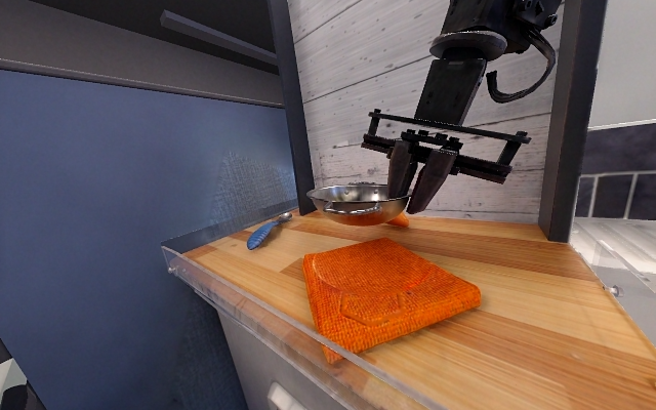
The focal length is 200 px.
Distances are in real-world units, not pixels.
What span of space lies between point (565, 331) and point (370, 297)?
0.325 feet

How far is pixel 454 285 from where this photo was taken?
129 mm

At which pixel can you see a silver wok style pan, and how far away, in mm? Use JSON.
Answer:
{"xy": [366, 195], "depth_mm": 223}

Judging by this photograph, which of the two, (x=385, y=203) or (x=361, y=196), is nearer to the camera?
(x=385, y=203)

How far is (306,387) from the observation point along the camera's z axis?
163 mm

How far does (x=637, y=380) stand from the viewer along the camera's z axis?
0.08 meters

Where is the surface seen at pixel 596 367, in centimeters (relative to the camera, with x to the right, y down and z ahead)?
(11.6, 7.1, 8.5)

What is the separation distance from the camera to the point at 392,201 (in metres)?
0.14

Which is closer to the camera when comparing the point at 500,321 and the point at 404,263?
the point at 500,321

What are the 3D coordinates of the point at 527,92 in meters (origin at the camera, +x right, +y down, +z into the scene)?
(0.109, -0.061, 0.107)

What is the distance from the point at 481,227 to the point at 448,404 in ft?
0.69

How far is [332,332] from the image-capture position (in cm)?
10.7

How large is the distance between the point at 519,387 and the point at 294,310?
0.12 metres

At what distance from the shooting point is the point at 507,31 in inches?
4.12

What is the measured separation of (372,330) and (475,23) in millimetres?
170

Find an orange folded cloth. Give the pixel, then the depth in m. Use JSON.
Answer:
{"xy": [352, 293], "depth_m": 0.135}

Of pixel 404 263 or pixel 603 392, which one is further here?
pixel 404 263

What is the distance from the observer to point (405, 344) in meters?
0.11

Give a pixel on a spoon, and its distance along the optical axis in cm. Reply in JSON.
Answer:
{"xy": [252, 241], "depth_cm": 25.4}

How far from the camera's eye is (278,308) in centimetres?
14.6
